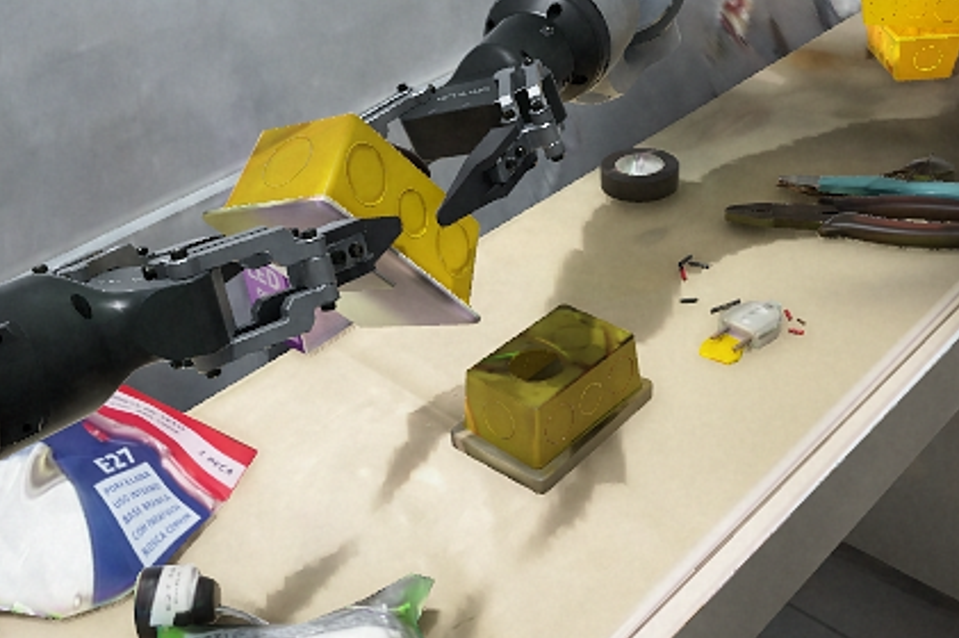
Measure the width of the junction box at (x=584, y=388) from the image. -> 8.3 cm
Which is the more faraway one, the junction box at (x=584, y=388) or the black tape roll? -> the black tape roll
Give an estimate of the overall length of the junction box at (x=584, y=388). -> 12.1 cm
